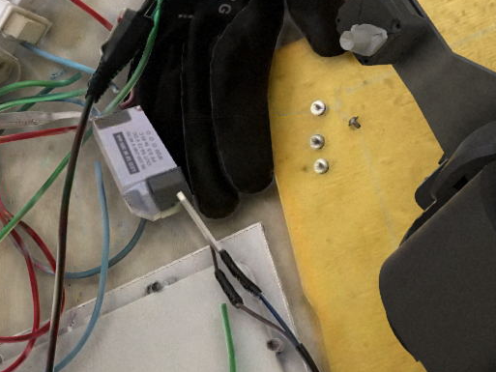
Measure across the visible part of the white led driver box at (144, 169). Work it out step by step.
Real span ≈ 6.1 cm
Endpoints: (118, 111), (166, 216)
Apparent span = √((166 − 118)² + (216 − 111)²) = 115 px
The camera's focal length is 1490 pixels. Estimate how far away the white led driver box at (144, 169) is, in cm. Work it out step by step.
Depth = focal length × real span / apparent span = 1490 × 6.1 / 115 = 79.0 cm
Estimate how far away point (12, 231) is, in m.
0.800
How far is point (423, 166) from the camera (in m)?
0.726
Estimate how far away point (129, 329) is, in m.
0.759
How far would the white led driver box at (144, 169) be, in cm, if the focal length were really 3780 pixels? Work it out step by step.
Depth = focal length × real span / apparent span = 3780 × 6.1 / 115 = 200.5 cm
